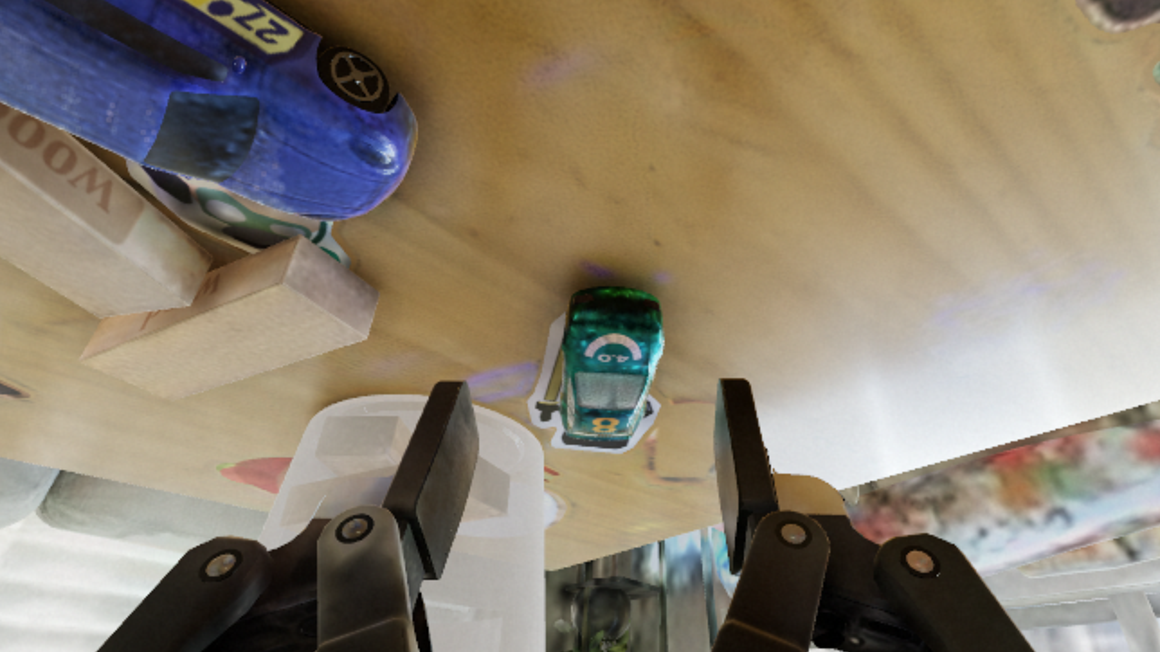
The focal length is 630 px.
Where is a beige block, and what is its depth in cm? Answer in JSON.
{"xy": [285, 314], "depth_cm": 14.3}
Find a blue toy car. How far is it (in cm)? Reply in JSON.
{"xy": [328, 141], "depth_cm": 9.7}
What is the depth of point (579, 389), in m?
0.170
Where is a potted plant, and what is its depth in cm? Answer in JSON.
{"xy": [615, 606], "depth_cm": 170.2}
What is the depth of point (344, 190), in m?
0.108
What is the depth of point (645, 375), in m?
0.169
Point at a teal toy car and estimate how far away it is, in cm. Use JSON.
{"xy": [609, 362], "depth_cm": 16.2}
